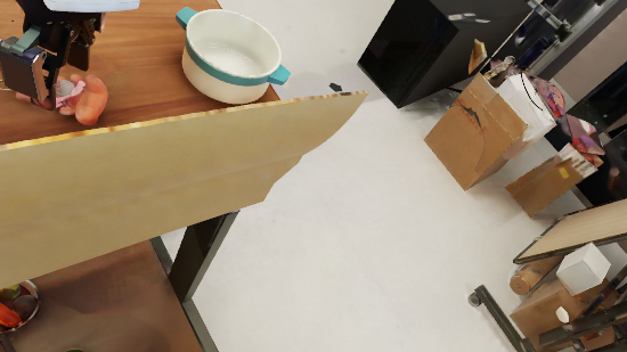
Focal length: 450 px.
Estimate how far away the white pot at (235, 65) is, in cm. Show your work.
Actual size ≈ 13.0 cm
Edges: (182, 60), (279, 46)
Size in pixels = √((279 - 182)² + (60 - 46)²) = 98 px
Depth = focal length · actual size / size in pixels = 450 · 13.0 / 98 = 59.7 cm
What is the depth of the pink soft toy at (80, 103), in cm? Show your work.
Actual size ≈ 5.0 cm
Edges: (79, 121), (82, 77)
Size in pixels = √((82 - 79)² + (121 - 77)²) = 44 px
Depth = focal length · actual size / size in pixels = 450 · 5.0 / 44 = 51.1 cm
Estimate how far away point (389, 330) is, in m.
1.408
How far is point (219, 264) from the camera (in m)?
1.278
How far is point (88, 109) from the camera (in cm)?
48.3
